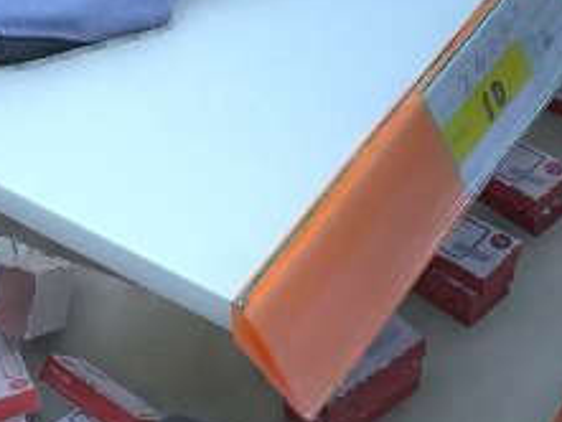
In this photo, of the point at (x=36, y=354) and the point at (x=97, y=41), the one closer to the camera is the point at (x=97, y=41).
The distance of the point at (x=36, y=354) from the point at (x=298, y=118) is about 45.1 centimetres.
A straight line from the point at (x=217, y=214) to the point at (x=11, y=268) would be 42.2 centimetres long.
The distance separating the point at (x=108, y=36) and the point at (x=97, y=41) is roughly 0.4 centimetres.
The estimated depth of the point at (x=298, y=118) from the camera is 41.7 centimetres.
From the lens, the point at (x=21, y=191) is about 40.1 centimetres away.
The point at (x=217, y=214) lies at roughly 39.3 centimetres from the camera.
